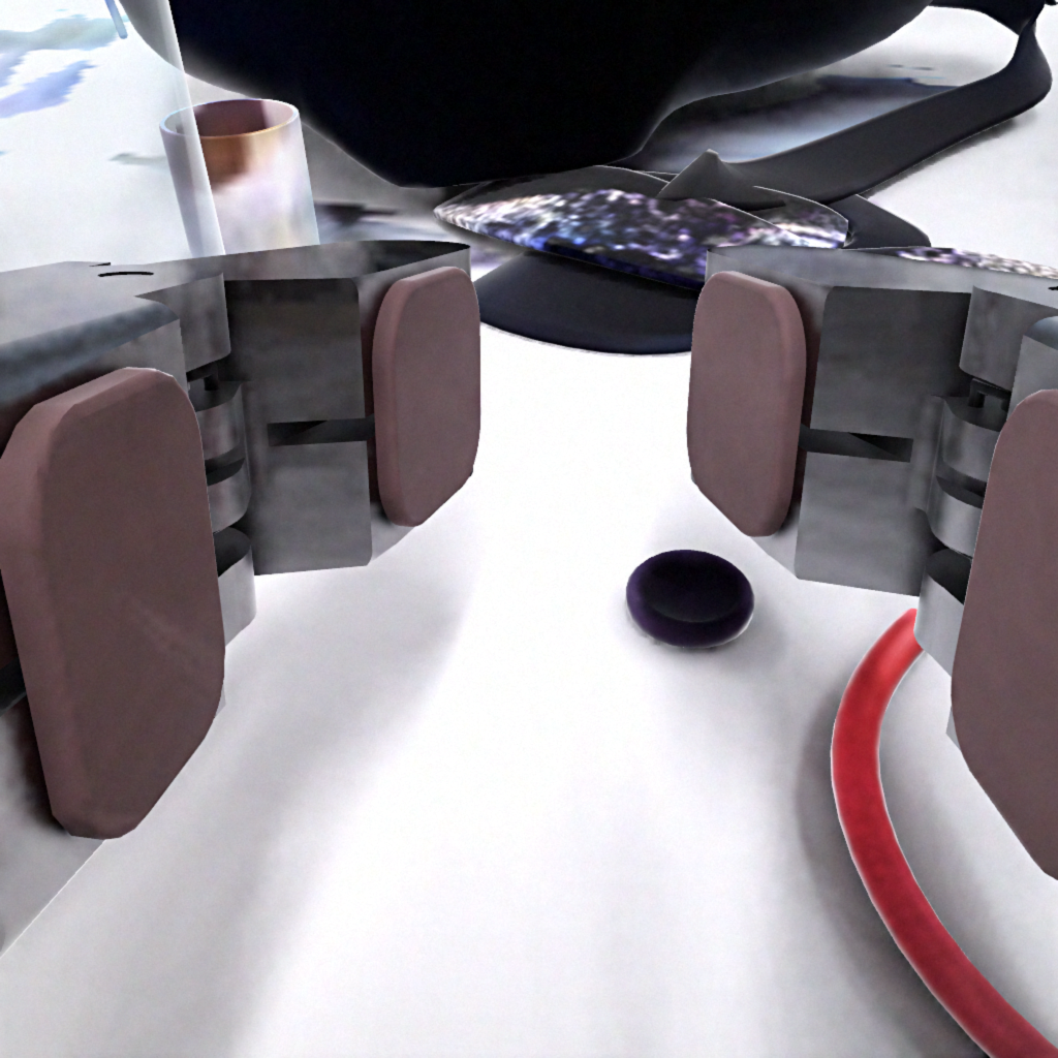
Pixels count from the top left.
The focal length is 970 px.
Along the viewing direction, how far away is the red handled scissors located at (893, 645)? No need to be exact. 15 cm
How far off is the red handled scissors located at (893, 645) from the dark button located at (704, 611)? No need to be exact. 3 cm
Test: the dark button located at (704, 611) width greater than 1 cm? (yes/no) Yes
